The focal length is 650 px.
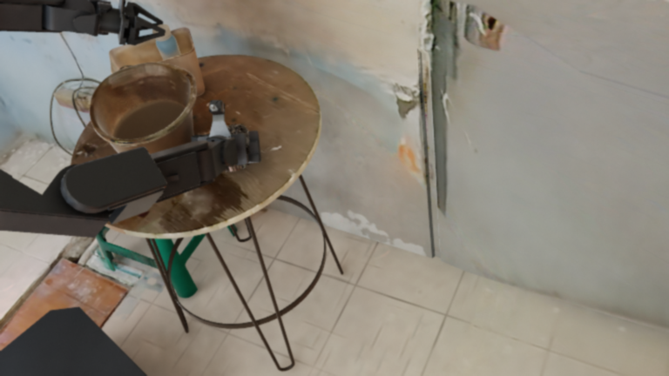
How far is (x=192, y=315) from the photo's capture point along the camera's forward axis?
1.775 metres

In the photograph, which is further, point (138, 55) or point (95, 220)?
point (138, 55)

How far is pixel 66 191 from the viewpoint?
96.2 cm

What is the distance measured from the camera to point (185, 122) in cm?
136.5

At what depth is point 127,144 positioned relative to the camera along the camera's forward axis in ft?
4.264

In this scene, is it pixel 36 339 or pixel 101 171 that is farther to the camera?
pixel 36 339

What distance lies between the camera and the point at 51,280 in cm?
226.0

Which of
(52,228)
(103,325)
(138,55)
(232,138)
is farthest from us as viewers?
(103,325)

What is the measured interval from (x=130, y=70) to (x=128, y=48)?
14.1cm

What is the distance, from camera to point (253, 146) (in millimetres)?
1368

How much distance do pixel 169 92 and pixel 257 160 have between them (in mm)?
292

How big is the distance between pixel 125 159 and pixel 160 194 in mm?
84

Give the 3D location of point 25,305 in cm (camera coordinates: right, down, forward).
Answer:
(-105.4, 40.3, 220.3)

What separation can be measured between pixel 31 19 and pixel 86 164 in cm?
57.4

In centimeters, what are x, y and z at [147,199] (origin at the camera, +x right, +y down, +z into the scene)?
(-31.1, 2.0, 107.4)

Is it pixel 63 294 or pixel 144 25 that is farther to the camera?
pixel 63 294

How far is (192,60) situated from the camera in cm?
153.6

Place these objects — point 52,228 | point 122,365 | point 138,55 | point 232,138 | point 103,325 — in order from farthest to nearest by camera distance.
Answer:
point 103,325
point 122,365
point 138,55
point 232,138
point 52,228

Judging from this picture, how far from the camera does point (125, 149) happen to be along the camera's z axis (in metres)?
1.345

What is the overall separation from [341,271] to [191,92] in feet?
2.947

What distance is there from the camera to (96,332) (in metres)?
1.798

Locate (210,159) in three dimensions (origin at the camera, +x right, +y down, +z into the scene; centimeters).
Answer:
(-23.2, -5.3, 120.6)

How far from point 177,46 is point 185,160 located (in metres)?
0.516
